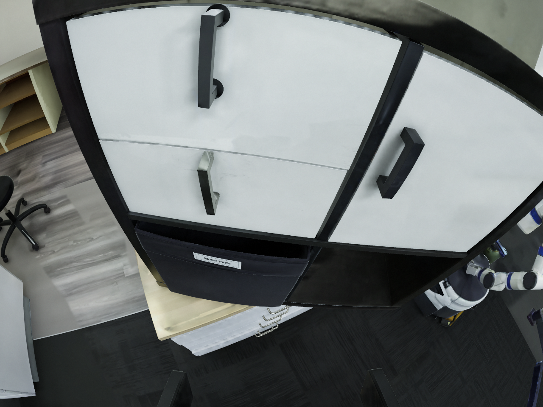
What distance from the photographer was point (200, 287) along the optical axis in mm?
607

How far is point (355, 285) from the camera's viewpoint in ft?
2.508

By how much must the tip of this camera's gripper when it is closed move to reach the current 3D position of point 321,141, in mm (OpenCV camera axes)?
(52, -153, 161)

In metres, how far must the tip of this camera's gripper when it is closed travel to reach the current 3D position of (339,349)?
1.608

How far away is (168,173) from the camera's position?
1.108 feet

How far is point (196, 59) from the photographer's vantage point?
211 millimetres

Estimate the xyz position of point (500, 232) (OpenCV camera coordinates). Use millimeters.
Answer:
(451, 58, 379)

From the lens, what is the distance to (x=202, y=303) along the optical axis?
714 mm

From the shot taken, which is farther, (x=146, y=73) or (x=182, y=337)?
(x=182, y=337)

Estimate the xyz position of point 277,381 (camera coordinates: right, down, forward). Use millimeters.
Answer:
(33, 1025, 1278)

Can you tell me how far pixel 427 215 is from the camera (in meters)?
0.361

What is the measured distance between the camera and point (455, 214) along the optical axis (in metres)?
0.355

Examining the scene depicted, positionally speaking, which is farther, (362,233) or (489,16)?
(489,16)

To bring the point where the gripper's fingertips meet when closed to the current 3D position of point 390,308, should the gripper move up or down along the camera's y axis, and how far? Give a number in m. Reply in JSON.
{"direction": "down", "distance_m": 0.249}

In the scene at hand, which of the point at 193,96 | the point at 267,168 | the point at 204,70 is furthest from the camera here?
the point at 267,168

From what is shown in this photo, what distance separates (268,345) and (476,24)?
1904mm

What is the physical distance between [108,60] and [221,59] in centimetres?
12.3

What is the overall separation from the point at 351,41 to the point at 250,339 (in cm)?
156.9

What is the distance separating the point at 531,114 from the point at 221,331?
103.3cm

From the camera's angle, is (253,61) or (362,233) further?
(362,233)

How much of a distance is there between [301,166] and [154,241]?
304 millimetres

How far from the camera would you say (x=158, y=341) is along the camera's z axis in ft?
4.344

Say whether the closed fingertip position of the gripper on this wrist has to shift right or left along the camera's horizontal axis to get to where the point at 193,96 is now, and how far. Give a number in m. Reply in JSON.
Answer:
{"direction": "left", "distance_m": 0.081}

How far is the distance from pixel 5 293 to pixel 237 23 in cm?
195.7

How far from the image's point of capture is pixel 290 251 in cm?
65.8

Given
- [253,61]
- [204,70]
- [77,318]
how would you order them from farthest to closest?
[77,318] > [253,61] > [204,70]

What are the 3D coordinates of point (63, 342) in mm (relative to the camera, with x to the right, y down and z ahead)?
(-1344, 900, 1155)
